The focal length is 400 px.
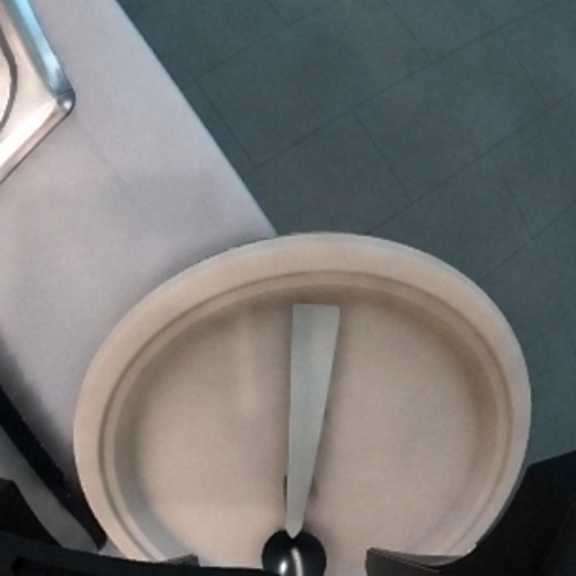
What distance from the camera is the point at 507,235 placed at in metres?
1.056

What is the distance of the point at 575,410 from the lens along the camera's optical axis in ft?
3.870

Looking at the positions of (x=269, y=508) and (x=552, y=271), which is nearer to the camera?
(x=269, y=508)

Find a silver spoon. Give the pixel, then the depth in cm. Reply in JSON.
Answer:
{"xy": [314, 376], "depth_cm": 16.2}

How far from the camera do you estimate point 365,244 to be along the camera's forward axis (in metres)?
0.143

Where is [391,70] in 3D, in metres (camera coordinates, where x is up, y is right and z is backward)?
(0.603, 0.297, -0.965)

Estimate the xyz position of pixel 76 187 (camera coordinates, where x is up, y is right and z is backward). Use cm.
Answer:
(4.8, -10.2, -16.7)

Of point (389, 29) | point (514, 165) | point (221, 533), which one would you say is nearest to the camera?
point (221, 533)

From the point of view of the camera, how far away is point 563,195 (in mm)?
1045

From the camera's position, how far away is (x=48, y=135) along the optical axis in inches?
6.35

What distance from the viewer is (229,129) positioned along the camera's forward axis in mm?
974

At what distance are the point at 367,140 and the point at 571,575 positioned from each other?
106.6cm

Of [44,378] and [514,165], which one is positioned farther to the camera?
[514,165]

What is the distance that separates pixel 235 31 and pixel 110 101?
98.7 cm

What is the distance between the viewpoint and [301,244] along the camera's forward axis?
14.2 cm

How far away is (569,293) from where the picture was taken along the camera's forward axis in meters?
1.100

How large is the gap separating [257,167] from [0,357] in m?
0.894

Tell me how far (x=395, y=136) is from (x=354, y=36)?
315 mm
